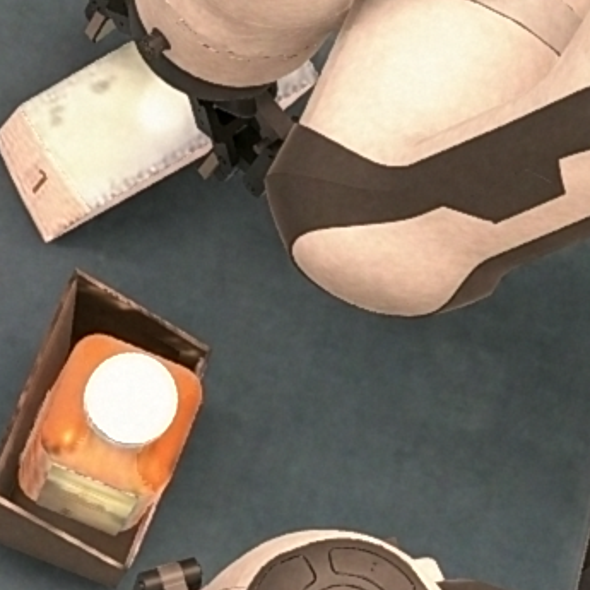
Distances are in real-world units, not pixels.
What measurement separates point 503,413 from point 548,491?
0.140 ft

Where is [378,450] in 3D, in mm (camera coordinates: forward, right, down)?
(2073, 39, 73)

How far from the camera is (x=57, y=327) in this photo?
193.0cm

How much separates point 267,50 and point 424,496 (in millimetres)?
340

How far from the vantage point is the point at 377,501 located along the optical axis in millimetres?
2067

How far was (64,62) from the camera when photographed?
6.833ft

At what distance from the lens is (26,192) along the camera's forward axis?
2056 millimetres

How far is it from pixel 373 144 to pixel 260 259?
0.379m

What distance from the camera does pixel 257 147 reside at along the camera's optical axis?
1.930 m

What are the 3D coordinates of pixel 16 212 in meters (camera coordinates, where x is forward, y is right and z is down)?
(2.062, -0.130, -0.038)

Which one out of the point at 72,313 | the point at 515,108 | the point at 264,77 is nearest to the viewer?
the point at 515,108

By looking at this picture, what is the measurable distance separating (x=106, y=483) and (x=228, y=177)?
16.3 centimetres

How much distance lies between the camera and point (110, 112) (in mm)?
2027

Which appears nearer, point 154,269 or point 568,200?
point 568,200

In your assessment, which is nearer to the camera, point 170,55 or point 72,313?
point 170,55

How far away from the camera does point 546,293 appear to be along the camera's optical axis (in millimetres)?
2107

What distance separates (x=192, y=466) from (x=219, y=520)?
29 mm

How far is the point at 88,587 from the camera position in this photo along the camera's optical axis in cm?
202.9

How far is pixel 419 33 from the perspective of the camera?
1.727 meters

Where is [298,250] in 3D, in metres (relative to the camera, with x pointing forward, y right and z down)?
(1.739, 0.001, -0.018)

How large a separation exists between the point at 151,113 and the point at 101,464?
197mm

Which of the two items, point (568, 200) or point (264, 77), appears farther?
point (264, 77)

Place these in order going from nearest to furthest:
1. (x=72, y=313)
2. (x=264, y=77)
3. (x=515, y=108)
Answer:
(x=515, y=108)
(x=264, y=77)
(x=72, y=313)
